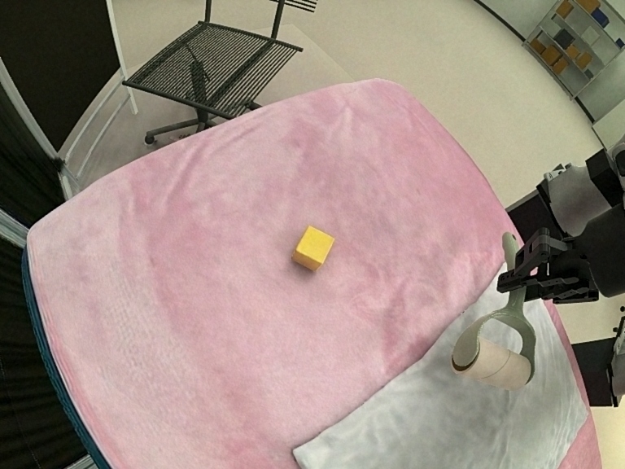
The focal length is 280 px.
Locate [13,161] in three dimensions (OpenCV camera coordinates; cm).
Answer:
(-68.2, -16.6, 36.9)

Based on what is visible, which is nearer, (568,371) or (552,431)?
(552,431)

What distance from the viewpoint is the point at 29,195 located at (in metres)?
0.42

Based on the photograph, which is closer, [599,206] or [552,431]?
[552,431]

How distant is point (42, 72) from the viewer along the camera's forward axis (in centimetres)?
46.5

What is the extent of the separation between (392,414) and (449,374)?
3.60 inches

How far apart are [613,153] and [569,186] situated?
14.79 inches

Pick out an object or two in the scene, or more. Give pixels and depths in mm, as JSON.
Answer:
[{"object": "yellow block", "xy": [308, 243], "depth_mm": 288}, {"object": "lint roller", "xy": [517, 298], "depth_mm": 250}, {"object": "paper roll", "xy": [507, 374], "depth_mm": 224}]

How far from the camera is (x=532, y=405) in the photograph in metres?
0.30

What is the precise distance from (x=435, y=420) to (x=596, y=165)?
1.076 ft

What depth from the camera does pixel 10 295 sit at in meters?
0.29

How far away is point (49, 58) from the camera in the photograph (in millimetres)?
463

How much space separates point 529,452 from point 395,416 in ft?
1.00

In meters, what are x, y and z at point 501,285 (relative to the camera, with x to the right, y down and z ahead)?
(0.211, 0.057, 0.264)

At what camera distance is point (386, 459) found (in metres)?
0.24

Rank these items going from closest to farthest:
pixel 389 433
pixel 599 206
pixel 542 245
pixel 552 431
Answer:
1. pixel 542 245
2. pixel 389 433
3. pixel 552 431
4. pixel 599 206

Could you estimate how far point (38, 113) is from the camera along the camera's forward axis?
1.701 ft

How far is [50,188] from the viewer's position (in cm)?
56.3
